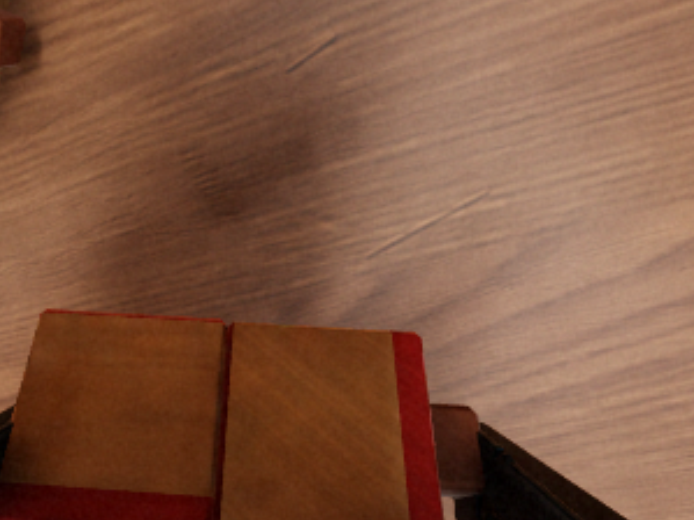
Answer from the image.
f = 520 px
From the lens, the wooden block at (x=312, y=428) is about 7.8 cm away.
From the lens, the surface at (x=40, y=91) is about 14.0 cm away.
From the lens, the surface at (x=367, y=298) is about 17.5 cm away.
